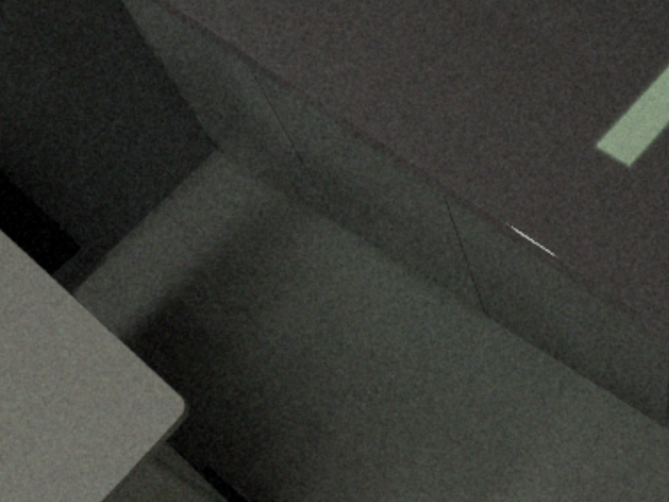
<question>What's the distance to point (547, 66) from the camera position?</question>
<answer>1.3 m</answer>
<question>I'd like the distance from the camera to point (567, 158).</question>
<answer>1.2 m</answer>
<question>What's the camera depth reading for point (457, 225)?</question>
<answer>1.7 m</answer>
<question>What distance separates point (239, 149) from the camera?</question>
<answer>2.3 m</answer>
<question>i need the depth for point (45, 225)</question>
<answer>2.2 m</answer>
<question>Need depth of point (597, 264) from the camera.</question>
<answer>1.1 m</answer>
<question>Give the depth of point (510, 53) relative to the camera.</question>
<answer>1.3 m</answer>
